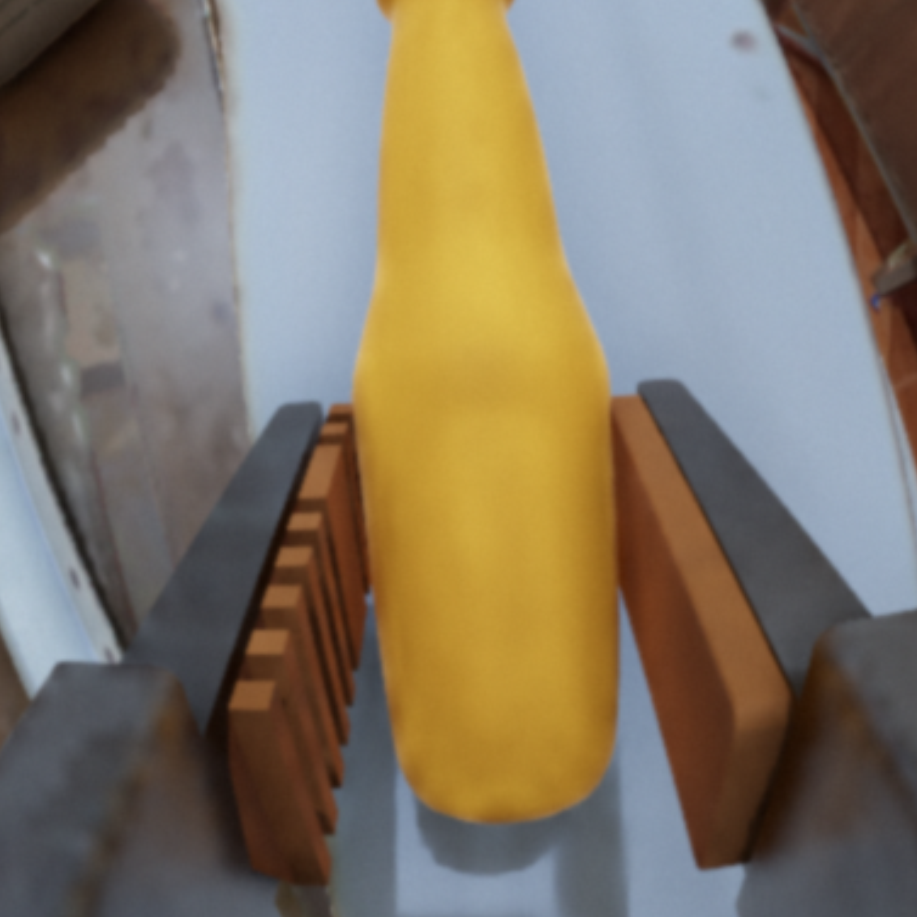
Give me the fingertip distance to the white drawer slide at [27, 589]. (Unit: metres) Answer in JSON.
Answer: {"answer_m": 0.137}
